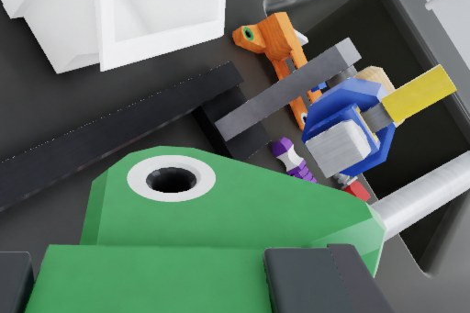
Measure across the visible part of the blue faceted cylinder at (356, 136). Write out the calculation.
Real span ≈ 6.0 cm
Opposite edges: (328, 89), (374, 166)
Apparent span = √((374 - 328)² + (166 - 89)²) = 90 px
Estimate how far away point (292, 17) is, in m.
0.89
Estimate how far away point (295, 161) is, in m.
0.55
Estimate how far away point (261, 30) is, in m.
0.60
